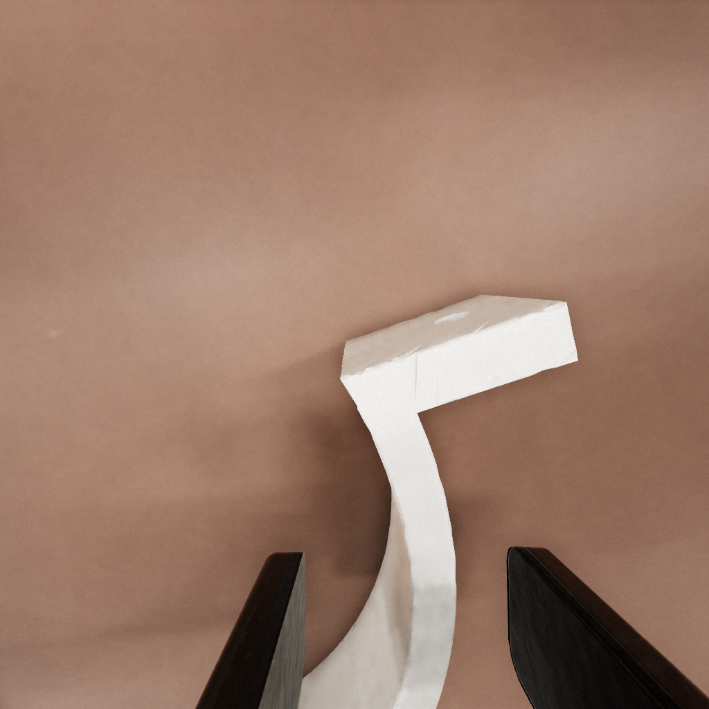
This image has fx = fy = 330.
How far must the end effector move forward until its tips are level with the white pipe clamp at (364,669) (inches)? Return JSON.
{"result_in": 0.3}
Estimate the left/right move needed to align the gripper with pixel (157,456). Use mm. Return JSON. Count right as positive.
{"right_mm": -53}
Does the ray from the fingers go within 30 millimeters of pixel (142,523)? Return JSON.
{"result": false}
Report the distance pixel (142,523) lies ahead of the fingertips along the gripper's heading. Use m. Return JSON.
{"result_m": 0.015}
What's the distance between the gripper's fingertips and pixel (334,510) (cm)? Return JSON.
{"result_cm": 2.2}
